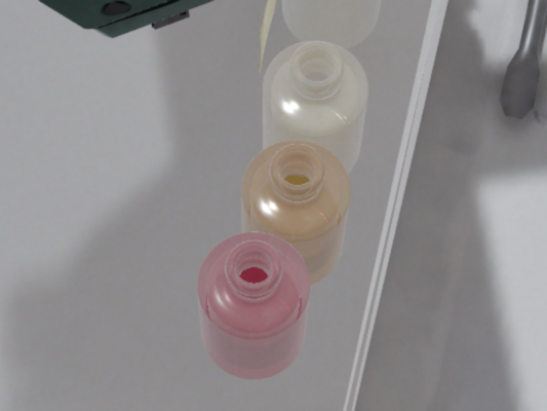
Question: Range to the metal spatula at <512, 90>? No need to be exact. Spell it out.
Answer: fifty-nine centimetres

Question: Is the small pink bottle at <271, 318> more than 36 centimetres from where the picture was taken? (yes/no)
Answer: yes

Question: In this picture, how far from the camera is the point at <484, 391>? No need to be exact. Spell it out.
Answer: fifty-six centimetres

Question: What depth does the camera see the point at <484, 92> at? No need to be exact. Spell it out.
Answer: fifty-nine centimetres

Question: Judging from the image, how far is the metal spatula at <512, 90> from the small pink bottle at <271, 318>? No need to be exact. Spell it out.
Answer: ten centimetres

Question: Say which is nearer to the lens: the point at <469, 58> or the point at <154, 25>.
Answer: the point at <154, 25>

Question: Compute the depth of the point at <464, 187> in camera coordinates. No need to be exact. Spell it out.
Answer: fifty-eight centimetres

Question: What's the range from the camera to the point at <477, 165>? No need to be exact. Spell it out.
Answer: fifty-eight centimetres

